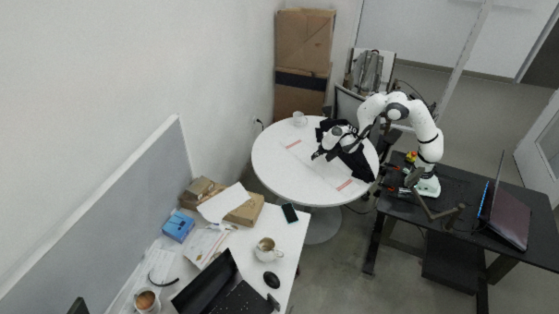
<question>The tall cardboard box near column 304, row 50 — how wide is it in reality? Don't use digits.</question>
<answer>Two feet.</answer>
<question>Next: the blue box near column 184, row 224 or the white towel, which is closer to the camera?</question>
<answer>The blue box.</answer>
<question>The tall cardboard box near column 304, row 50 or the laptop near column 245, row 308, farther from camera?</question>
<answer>The tall cardboard box.</answer>
